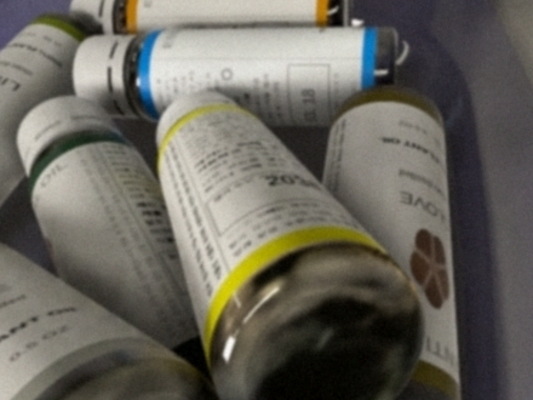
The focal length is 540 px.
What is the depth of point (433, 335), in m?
0.074
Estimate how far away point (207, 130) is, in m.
0.092
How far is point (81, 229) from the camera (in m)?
0.092
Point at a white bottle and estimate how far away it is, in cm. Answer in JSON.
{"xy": [348, 353], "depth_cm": 5.7}
